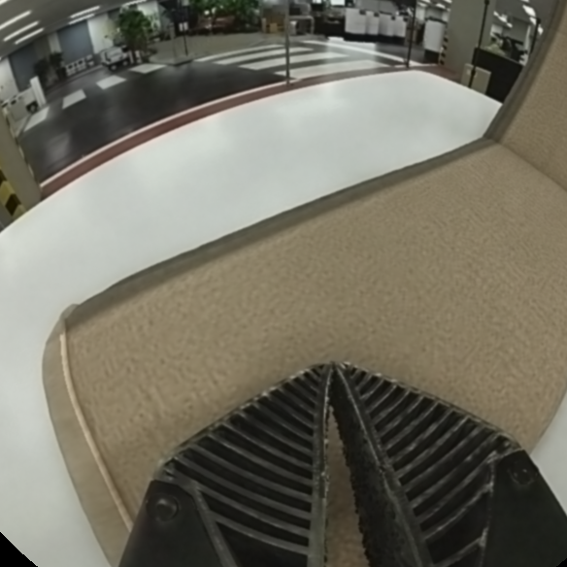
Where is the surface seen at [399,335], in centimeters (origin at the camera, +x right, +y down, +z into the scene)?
(4.5, 2.1, 10.3)

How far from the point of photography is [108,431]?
8.1 cm

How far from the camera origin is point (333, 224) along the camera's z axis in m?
0.137

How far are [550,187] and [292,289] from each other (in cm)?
26.0

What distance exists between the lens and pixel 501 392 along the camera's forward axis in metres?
0.082

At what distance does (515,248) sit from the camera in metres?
0.126

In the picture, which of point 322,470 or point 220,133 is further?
point 220,133

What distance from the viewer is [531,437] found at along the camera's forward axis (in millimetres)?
65

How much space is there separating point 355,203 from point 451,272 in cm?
6.4

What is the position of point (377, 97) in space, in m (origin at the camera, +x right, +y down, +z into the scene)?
(0.116, -0.229, 0.281)

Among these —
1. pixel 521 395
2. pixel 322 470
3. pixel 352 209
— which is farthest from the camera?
pixel 352 209

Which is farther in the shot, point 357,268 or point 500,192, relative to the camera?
point 500,192

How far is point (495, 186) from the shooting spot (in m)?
0.162

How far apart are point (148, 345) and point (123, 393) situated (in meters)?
0.022

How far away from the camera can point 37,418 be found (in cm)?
8.8

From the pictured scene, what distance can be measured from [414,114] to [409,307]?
0.867 ft

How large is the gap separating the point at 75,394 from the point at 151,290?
0.057 metres

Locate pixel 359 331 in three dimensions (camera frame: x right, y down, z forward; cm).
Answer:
(2.9, 1.9, 10.5)

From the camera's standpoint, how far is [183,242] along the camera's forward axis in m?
0.147

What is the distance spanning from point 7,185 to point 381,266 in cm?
194.2

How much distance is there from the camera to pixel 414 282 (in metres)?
0.118

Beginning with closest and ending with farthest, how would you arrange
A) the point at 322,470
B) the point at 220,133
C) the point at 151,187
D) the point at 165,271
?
the point at 322,470, the point at 165,271, the point at 151,187, the point at 220,133
